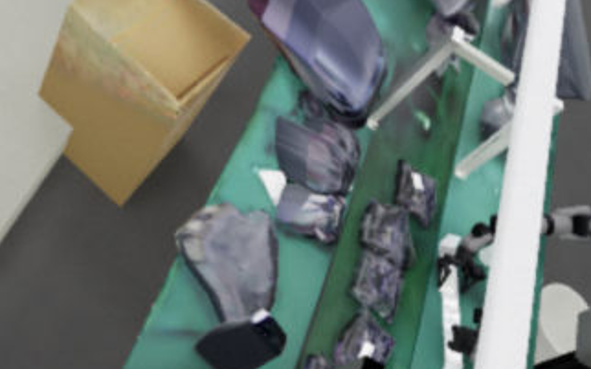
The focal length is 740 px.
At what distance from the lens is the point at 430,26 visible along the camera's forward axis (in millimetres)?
2729

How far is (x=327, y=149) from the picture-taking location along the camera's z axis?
2.178m

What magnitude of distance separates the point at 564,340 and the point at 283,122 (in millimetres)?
1672

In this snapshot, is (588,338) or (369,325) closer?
(369,325)

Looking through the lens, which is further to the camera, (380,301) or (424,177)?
(424,177)

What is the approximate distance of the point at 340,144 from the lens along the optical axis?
2249 millimetres

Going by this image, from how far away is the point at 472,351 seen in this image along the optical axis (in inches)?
82.44

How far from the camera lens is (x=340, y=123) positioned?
91.62 inches

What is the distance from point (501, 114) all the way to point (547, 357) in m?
0.987

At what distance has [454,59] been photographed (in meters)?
2.735

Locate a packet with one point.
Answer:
[379,217]

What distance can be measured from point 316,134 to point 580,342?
101.0 centimetres

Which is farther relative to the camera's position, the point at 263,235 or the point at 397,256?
the point at 397,256

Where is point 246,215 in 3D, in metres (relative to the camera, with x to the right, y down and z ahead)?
(-0.134, 0.085, 2.062)

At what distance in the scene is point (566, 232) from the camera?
2.299 metres

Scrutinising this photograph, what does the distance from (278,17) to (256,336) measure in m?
1.114

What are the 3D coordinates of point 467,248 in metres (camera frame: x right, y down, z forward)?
(0.515, 0.192, 2.231)

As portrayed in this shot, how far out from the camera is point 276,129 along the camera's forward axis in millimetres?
2260
